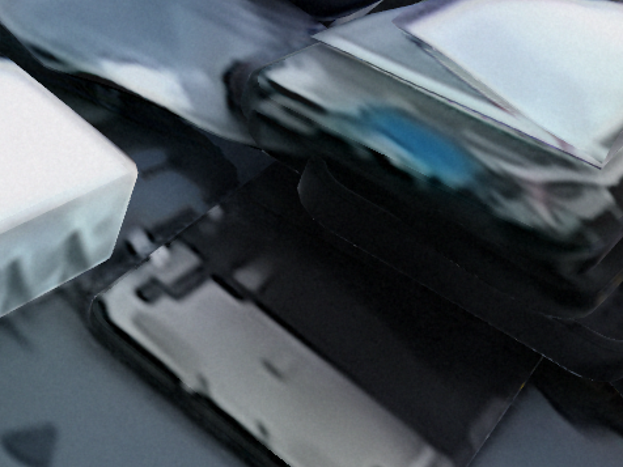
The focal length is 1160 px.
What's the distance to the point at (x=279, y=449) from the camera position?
19.3 cm

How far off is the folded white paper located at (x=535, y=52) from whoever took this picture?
23.4 cm

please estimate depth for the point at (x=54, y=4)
21.7 cm

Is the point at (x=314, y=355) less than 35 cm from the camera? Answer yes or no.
yes

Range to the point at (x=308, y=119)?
21.3 cm

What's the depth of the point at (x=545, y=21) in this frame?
24.7 cm

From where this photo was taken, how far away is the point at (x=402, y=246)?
20.5 cm

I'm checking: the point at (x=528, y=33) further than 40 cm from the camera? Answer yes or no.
no

